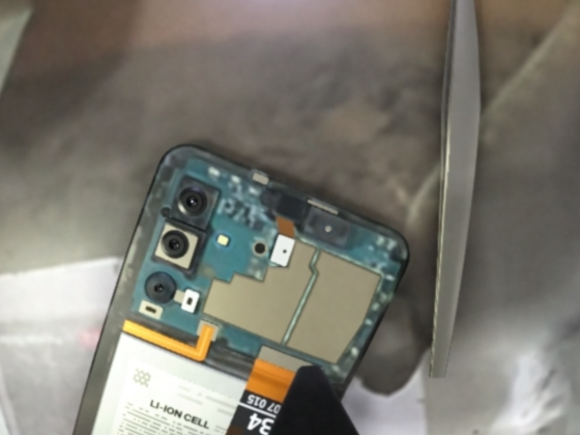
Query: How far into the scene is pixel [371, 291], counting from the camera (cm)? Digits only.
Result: 13.6
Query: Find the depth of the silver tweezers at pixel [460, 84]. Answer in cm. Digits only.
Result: 12.7
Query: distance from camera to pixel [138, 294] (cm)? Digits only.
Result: 13.8
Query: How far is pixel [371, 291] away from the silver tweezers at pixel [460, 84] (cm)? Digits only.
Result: 6.1
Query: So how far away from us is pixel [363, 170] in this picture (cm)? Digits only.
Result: 13.9
